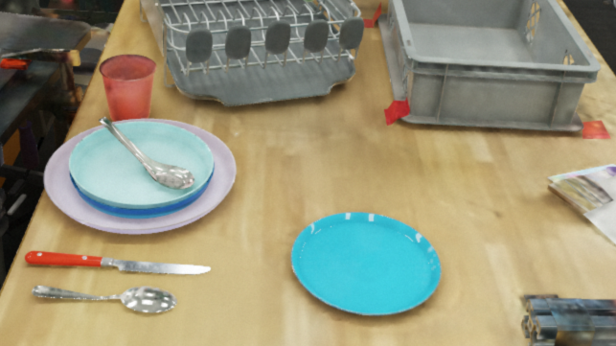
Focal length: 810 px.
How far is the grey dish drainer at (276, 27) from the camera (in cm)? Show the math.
True size ~ 33.4 cm
Edges: (151, 28), (363, 27)
Size in the image = sqrt((363 - 151)**2 + (28 - 27)**2) = 212 px
Depth = focal length * true size / size in the image = 810 * 33.4 / 212 = 127.6 cm
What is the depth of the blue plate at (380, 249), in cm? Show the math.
True size ~ 17.8 cm
Edges: (291, 263), (440, 263)
Size in the image = 440 - 291 = 149 px
Depth = focal length * true size / size in the image = 810 * 17.8 / 149 = 96.8 cm
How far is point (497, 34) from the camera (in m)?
1.57
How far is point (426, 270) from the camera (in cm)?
96.5
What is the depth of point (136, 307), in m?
0.88
